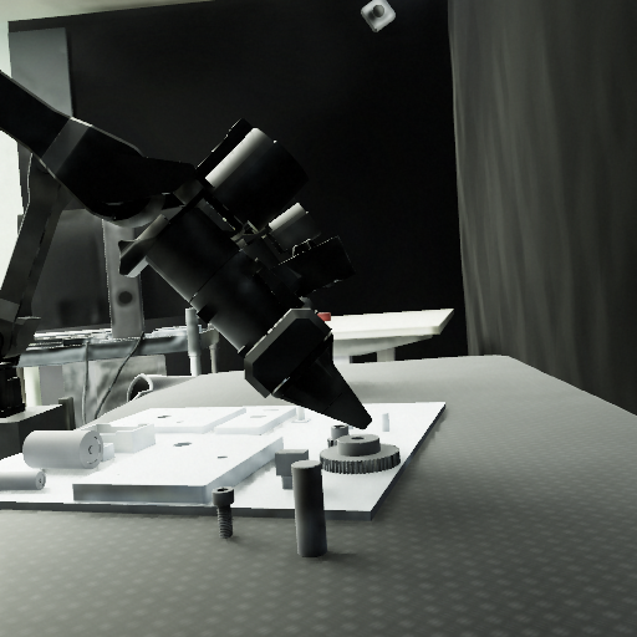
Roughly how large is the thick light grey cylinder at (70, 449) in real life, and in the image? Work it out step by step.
Real size: about 6.7 cm
Endpoints: (22, 449), (103, 449)
Size in pixels = 103 - 22 = 81 px
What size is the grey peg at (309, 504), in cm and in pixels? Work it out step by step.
Real size: about 5.1 cm
Endpoints: (306, 460), (313, 557)
Size in pixels = sqrt((313 - 306)^2 + (557 - 460)^2) = 97 px
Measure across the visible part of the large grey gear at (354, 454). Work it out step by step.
Real size: about 6.3 cm
Endpoints: (318, 454), (400, 454)
Size in pixels = 400 - 318 = 82 px
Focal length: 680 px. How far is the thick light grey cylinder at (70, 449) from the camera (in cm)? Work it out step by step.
Distance from the camera = focal length * real size / size in pixels = 680 * 6.7 / 81 = 56.2 cm
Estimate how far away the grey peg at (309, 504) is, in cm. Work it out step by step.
Distance from the camera = focal length * real size / size in pixels = 680 * 5.1 / 97 = 35.8 cm
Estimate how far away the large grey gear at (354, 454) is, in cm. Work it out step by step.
Distance from the camera = focal length * real size / size in pixels = 680 * 6.3 / 82 = 52.2 cm
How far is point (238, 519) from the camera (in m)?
0.44
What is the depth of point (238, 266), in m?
0.50
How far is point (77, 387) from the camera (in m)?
2.11
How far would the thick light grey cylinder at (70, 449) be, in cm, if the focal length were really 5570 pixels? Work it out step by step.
Distance from the camera = focal length * real size / size in pixels = 5570 * 6.7 / 81 = 460.7 cm
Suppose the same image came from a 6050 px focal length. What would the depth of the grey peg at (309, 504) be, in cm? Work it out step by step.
Distance from the camera = focal length * real size / size in pixels = 6050 * 5.1 / 97 = 318.1 cm
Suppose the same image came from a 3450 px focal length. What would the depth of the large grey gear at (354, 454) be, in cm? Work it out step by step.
Distance from the camera = focal length * real size / size in pixels = 3450 * 6.3 / 82 = 265.1 cm
